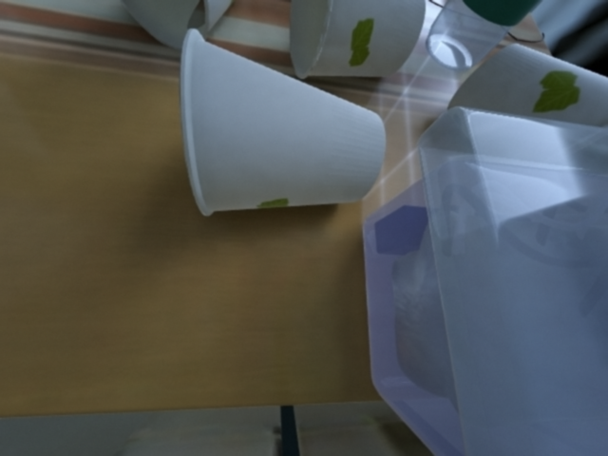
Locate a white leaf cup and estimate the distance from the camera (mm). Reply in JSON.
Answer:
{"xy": [244, 141], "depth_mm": 64}

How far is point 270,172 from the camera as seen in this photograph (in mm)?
73

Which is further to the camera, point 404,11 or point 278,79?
point 404,11

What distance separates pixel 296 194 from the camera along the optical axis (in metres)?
0.09

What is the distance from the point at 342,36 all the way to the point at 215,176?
5.11 inches

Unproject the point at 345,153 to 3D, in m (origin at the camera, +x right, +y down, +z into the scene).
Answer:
(0.018, -0.033, 0.081)

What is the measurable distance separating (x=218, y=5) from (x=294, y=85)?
13.3 centimetres

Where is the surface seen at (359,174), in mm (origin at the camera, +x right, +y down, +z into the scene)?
(27, -26, 89)

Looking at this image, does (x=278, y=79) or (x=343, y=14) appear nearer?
(x=278, y=79)

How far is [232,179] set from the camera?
6.9 centimetres

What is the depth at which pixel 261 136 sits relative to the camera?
0.07 metres

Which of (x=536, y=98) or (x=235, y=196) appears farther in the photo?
(x=536, y=98)

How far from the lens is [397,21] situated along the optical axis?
125 mm

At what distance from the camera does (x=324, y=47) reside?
120mm

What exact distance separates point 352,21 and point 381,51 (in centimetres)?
3.5

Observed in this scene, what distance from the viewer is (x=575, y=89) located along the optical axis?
108mm

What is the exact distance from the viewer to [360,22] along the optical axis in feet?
0.38

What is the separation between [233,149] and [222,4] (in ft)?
0.54
